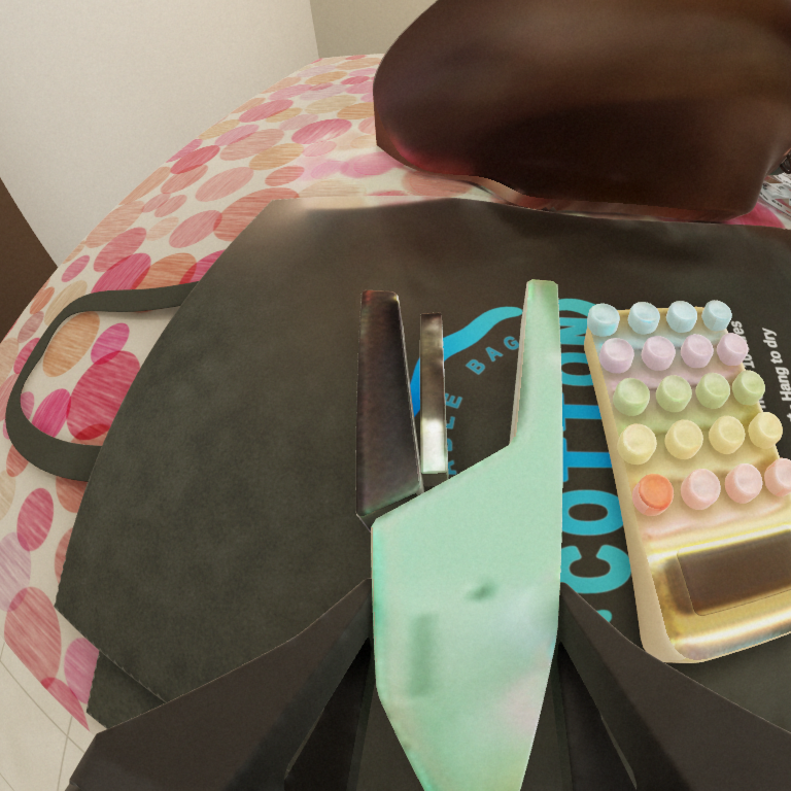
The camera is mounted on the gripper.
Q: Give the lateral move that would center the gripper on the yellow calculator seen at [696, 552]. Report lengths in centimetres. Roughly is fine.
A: I'd say 7 centimetres to the right.
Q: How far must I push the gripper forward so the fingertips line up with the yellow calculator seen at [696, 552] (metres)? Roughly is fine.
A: Around 0.02 metres to go.
